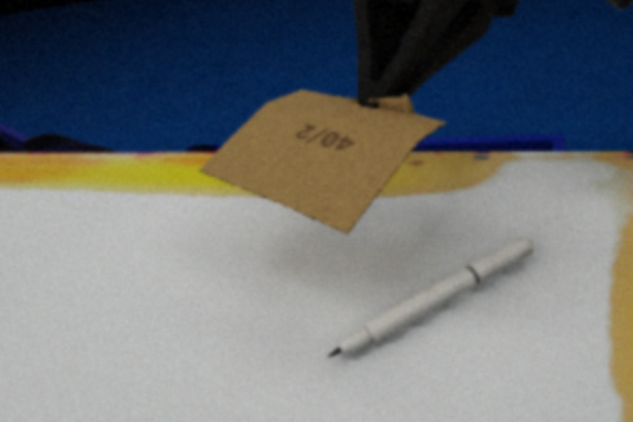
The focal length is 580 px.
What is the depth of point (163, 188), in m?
0.48
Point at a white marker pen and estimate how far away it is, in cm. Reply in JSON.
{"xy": [386, 320], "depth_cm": 30.1}
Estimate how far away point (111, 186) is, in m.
0.50
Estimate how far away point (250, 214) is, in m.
0.42
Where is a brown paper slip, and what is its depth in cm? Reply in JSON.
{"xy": [331, 165], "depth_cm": 29.7}
